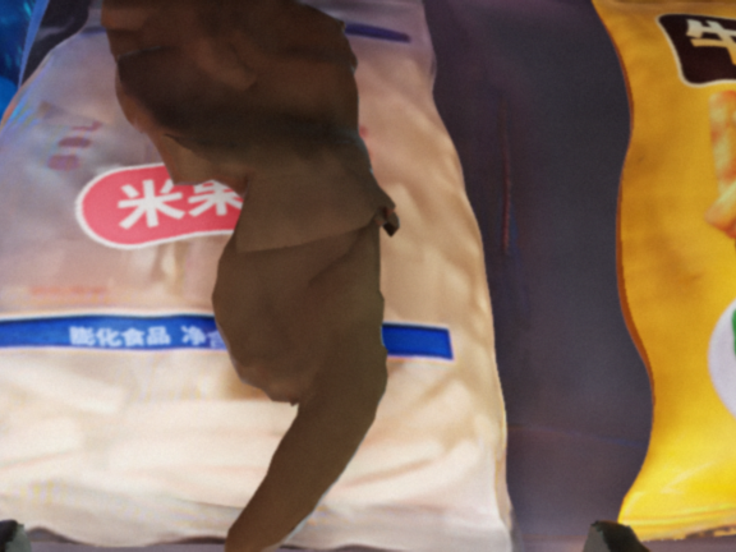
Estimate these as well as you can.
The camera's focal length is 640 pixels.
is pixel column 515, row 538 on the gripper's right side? Yes
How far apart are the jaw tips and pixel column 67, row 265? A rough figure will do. Around 13 cm
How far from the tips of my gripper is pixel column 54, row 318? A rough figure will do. Around 12 cm
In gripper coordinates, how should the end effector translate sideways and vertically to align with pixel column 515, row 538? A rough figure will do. Right: 6 cm, down: 7 cm
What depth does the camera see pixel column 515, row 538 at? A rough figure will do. Around 18 cm
